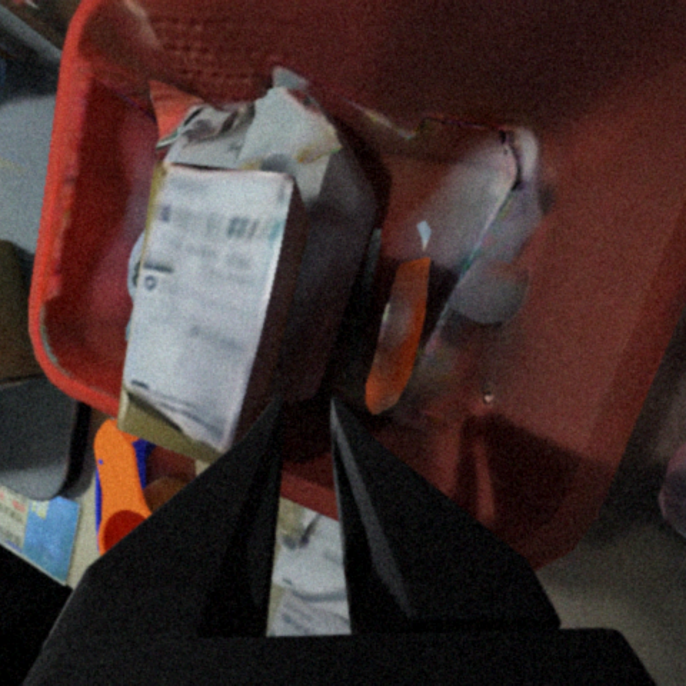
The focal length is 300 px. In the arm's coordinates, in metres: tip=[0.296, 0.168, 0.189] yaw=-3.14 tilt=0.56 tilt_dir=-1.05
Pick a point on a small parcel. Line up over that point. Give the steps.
Small parcel: pixel (187, 313)
Where the gripper would land: (357, 364)
Error right in the picture ≈ -0.066 m
Error up in the picture ≈ 0.038 m
Picture right, in the arm's axes = (cos(yaw), sin(yaw)) = (cos(-3.14), sin(-3.14)) = (-1.000, -0.002)
Picture up, in the arm's axes = (-sin(yaw), cos(yaw)) = (0.002, -1.000)
Move = error right × picture right + error up × picture up = -0.066 × (-1.000, -0.002) + 0.038 × (0.002, -1.000) = (0.066, -0.038) m
Target = tip + move = (0.296, 0.168) + (0.066, -0.038) = (0.362, 0.130) m
Length of the move = √(0.066² + (-0.038)²) = 0.076 m
Lined up before moving (within 0.02 m)? 0.076 ≥ 0.02, so no
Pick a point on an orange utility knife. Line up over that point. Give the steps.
Orange utility knife: pixel (399, 312)
Where the gripper would land: (357, 364)
Error right in the picture ≈ 0.033 m
Error up in the picture ≈ 0.043 m
Picture right, in the arm's axes = (cos(yaw), sin(yaw)) = (cos(-3.14), sin(-3.14)) = (-1.000, -0.002)
Picture up, in the arm's axes = (-sin(yaw), cos(yaw)) = (0.002, -1.000)
Move = error right × picture right + error up × picture up = 0.033 × (-1.000, -0.002) + 0.043 × (0.002, -1.000) = (-0.033, -0.043) m
Target = tip + move = (0.296, 0.168) + (-0.033, -0.043) = (0.263, 0.125) m
Length of the move = √((-0.033)² + (-0.043)²) = 0.054 m
Lined up before moving (within 0.02 m)? 0.054 ≥ 0.02, so no
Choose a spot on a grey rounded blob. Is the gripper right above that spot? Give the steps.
Grey rounded blob: pixel (508, 283)
Where the gripper would land: (357, 364)
Error right in the picture ≈ 0.103 m
Error up in the picture ≈ 0.061 m
Picture right, in the arm's axes = (cos(yaw), sin(yaw)) = (cos(-3.14), sin(-3.14)) = (-1.000, -0.002)
Picture up, in the arm's axes = (-sin(yaw), cos(yaw)) = (0.002, -1.000)
Move = error right × picture right + error up × picture up = 0.103 × (-1.000, -0.002) + 0.061 × (0.002, -1.000) = (-0.103, -0.061) m
Target = tip + move = (0.296, 0.168) + (-0.103, -0.061) = (0.193, 0.107) m
Length of the move = √((-0.103)² + (-0.061)²) = 0.120 m
Lined up (within 0.02 m)? 0.120 ≥ 0.02, so no
